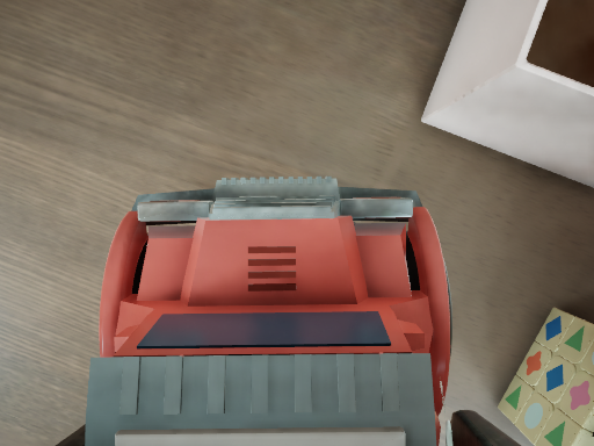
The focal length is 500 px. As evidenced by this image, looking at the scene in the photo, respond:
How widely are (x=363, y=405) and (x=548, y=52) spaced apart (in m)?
0.232

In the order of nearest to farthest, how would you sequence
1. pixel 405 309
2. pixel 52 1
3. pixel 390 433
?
pixel 390 433, pixel 405 309, pixel 52 1

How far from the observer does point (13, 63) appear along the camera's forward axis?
0.759 ft

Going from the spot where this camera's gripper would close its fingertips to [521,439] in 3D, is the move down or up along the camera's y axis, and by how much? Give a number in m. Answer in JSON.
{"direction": "down", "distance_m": 0.064}

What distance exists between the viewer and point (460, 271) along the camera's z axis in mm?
240

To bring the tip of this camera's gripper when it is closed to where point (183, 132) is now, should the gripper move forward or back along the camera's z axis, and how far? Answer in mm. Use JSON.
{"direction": "forward", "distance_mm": 140}

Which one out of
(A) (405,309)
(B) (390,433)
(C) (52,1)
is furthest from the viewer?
(C) (52,1)

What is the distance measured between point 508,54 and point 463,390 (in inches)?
6.52

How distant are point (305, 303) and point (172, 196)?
0.119ft

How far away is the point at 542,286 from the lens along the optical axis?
24.1cm

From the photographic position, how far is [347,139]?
0.772ft

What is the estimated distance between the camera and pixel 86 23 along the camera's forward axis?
0.757 feet

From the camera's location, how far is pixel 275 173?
0.236 meters

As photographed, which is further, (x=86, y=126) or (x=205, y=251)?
(x=86, y=126)

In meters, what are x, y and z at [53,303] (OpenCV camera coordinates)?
(-0.115, 0.038, 0.238)

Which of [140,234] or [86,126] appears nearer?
[140,234]

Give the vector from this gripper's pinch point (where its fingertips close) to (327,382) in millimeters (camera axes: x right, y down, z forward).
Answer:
(6, -25, -41)

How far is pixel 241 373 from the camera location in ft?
0.174

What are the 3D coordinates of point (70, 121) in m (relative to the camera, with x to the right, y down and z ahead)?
(-0.105, -0.047, 0.233)

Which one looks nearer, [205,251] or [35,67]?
[205,251]

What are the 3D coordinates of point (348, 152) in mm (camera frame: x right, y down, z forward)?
(24, -33, 236)

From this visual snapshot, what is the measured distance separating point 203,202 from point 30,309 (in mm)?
191

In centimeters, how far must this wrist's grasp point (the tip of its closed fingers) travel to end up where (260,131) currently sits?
16.5

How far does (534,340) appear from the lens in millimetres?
242

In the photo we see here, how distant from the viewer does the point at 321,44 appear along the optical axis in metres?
0.233

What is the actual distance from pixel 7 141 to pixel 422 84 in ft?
0.641

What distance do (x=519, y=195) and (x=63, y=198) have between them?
0.705ft
